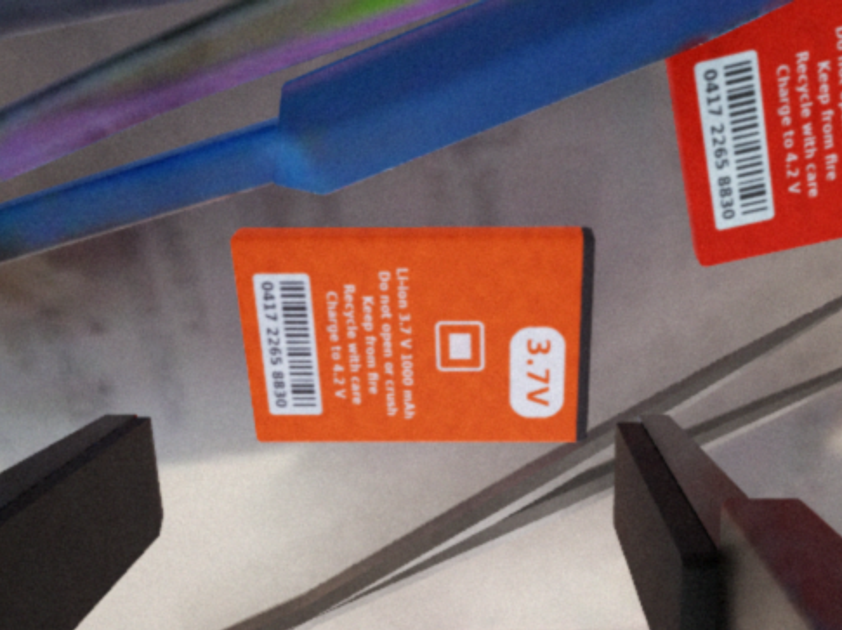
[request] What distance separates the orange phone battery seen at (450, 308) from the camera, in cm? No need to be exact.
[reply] approximately 13 centimeters
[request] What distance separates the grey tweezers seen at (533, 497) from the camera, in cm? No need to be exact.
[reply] approximately 15 centimeters
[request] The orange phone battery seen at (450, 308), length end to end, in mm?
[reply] approximately 51 millimeters
